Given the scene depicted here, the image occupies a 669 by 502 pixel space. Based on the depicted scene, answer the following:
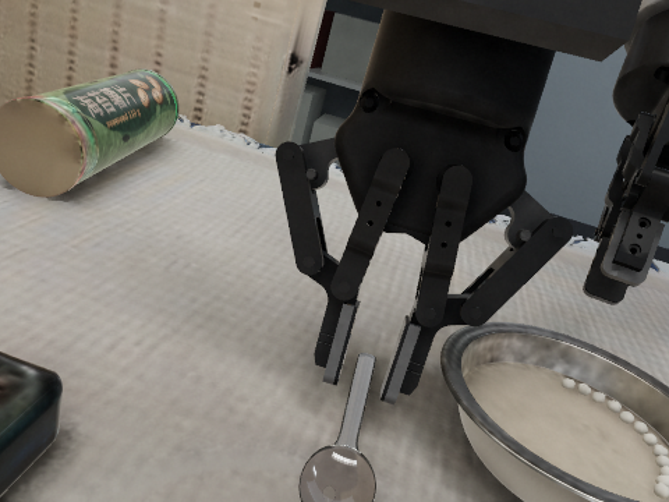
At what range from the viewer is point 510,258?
0.256 m

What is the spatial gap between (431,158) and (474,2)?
7.9 cm

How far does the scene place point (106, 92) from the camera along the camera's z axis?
0.468 metres

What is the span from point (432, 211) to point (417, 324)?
0.050 m

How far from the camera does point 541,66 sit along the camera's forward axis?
242 millimetres

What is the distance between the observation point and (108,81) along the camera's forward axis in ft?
1.621

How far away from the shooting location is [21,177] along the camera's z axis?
1.358ft

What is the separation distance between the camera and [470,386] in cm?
30.2

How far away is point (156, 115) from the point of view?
1.758ft

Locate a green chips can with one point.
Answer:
(106, 103)

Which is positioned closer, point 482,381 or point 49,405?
point 49,405

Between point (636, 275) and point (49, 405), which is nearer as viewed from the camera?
point (49, 405)

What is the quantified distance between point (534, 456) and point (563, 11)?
6.31 inches

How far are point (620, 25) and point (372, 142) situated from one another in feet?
0.343

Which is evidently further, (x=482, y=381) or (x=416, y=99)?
(x=482, y=381)

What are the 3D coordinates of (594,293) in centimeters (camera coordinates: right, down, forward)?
(15.4, 2.5, 36.5)

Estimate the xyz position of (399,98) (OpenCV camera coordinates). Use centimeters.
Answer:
(2.6, -6.1, 24.4)

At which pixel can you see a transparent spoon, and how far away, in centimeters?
(328,476), 24.8 centimeters

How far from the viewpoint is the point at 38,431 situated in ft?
0.676
